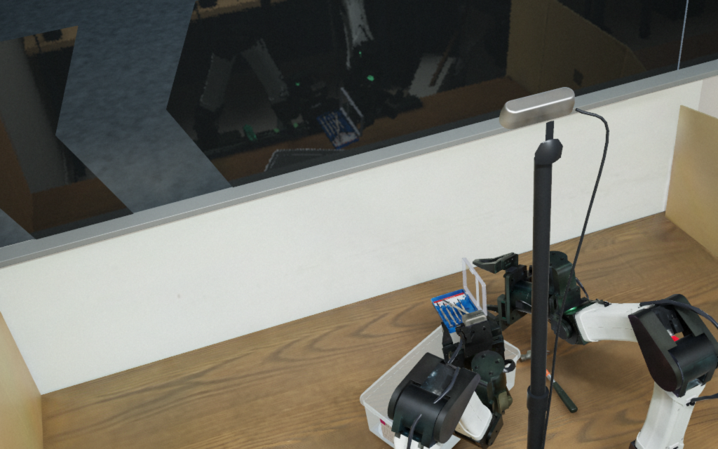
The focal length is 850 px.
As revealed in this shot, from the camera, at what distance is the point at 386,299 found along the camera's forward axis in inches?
80.99

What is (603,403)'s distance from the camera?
68.73 inches

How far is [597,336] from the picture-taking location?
56.26 inches

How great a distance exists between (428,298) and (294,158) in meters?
0.50

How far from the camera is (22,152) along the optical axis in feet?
5.30

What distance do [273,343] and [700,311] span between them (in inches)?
40.34

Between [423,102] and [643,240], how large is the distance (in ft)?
2.37

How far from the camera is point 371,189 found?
6.196ft

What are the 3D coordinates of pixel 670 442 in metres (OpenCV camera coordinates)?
(0.502, 0.351, 1.368)

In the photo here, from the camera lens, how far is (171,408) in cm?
183.9

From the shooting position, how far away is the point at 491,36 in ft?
5.94

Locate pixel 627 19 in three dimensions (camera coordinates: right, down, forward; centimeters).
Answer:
(60.1, -45.9, 190.2)

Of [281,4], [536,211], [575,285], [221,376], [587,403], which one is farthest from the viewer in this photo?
[221,376]

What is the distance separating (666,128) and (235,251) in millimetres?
1084

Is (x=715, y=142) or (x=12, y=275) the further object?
(x=715, y=142)

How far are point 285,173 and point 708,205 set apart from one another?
1.03m

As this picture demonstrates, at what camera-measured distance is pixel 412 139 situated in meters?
1.89

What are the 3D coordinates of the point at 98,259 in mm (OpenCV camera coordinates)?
(-540, 72, 1760)

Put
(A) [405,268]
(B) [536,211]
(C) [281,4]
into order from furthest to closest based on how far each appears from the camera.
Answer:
(A) [405,268], (C) [281,4], (B) [536,211]

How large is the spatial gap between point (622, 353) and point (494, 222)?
0.43m

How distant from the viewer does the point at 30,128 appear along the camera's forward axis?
5.232 feet

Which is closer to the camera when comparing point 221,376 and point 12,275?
point 12,275

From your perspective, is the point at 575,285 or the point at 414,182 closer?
the point at 575,285
